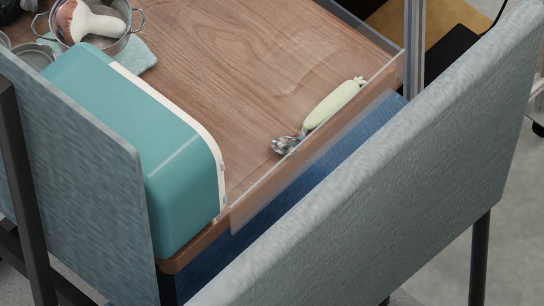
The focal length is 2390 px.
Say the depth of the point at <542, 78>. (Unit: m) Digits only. 3.46
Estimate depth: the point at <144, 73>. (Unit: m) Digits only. 2.82
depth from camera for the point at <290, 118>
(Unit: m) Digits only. 2.78
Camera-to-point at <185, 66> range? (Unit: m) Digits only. 2.83
